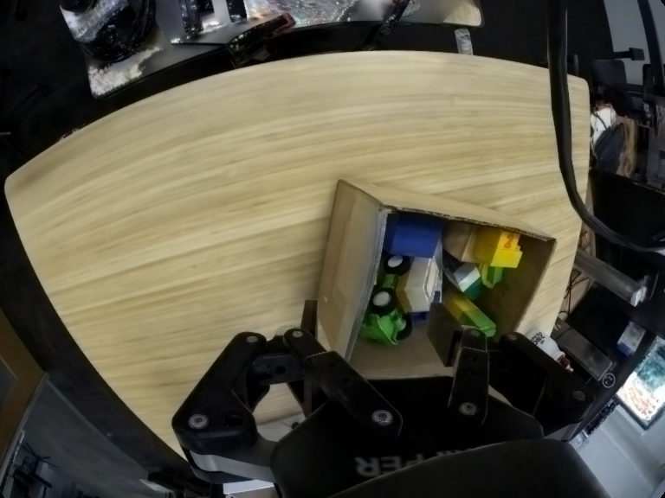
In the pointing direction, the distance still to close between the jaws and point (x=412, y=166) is 0.151 m.
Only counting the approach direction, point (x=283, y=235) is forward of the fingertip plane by 0.132 m.
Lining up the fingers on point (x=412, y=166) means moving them 0.063 m right and 0.096 m up.
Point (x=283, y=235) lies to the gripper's left.
